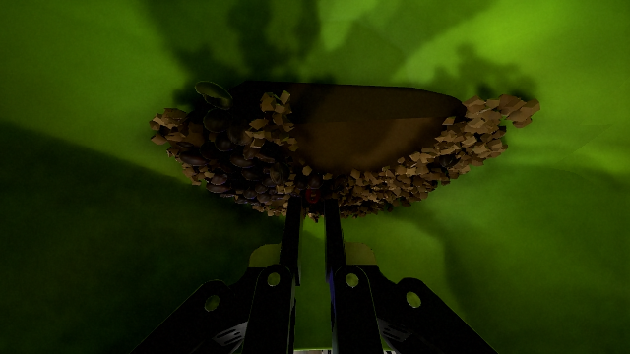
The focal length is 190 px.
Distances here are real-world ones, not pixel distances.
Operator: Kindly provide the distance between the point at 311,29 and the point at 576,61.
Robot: 68 mm.
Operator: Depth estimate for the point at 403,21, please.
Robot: 53 mm.
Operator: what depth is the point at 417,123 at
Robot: 70 mm.
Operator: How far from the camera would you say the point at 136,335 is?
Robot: 74 mm.
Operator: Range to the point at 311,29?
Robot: 56 mm.
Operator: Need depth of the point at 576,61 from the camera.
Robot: 46 mm.
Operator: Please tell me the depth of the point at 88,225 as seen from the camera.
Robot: 64 mm.
